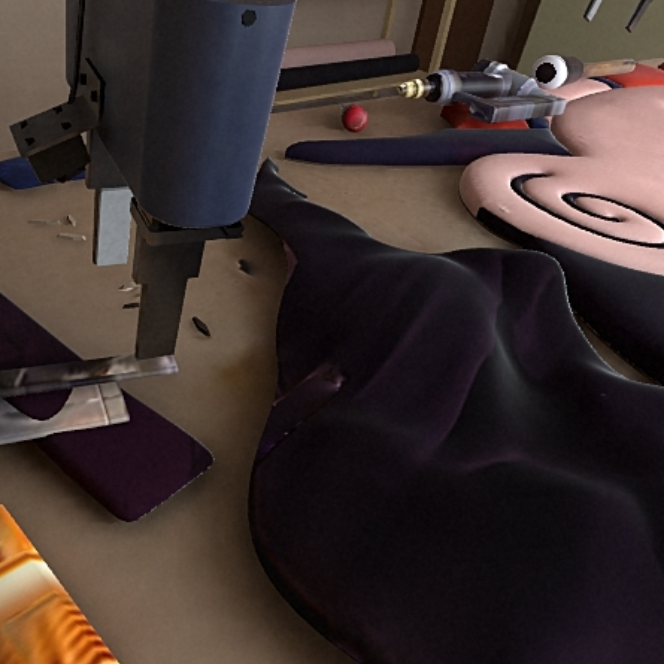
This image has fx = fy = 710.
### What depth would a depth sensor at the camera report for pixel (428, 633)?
About 30 centimetres.

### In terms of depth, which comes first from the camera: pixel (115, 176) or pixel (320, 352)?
Pixel (115, 176).

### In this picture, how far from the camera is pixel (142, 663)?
About 29 centimetres.

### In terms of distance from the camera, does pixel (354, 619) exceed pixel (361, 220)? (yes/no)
No.

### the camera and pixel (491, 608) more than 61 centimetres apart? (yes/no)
No.

